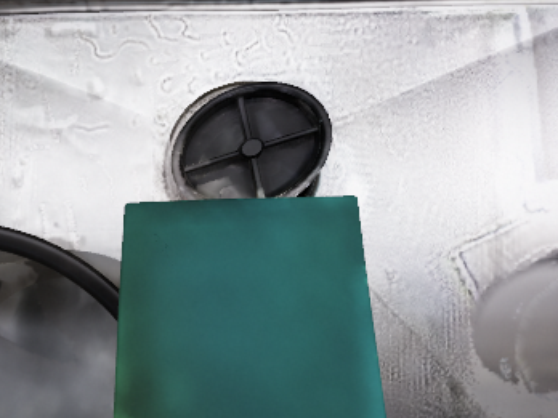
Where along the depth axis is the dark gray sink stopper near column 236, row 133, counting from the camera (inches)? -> 13.8 inches
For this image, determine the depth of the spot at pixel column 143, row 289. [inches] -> 6.1 inches
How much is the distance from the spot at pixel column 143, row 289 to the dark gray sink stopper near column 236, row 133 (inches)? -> 8.2 inches
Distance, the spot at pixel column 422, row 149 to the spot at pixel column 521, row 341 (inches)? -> 5.4 inches
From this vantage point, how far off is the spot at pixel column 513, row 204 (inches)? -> 14.1 inches
